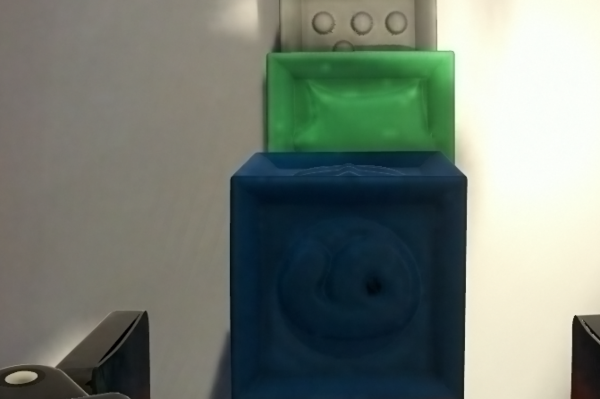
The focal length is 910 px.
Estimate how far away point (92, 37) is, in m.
0.363
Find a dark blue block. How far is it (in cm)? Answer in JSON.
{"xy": [342, 296], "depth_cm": 21.0}
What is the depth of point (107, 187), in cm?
36.9
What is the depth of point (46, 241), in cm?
37.1
